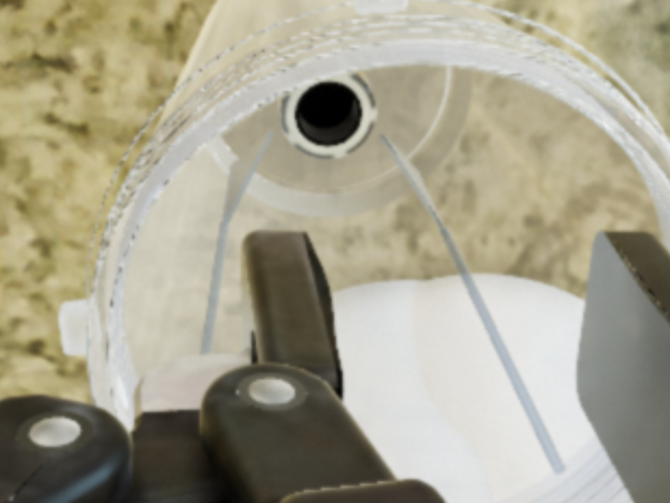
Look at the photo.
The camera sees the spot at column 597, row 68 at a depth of 383 millimeters.
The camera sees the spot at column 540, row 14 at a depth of 377 millimeters.
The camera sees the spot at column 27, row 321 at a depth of 397 millimeters.
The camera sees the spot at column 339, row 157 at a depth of 366 millimeters.
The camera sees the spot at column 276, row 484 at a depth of 112 millimeters.
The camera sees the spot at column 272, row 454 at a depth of 116 millimeters.
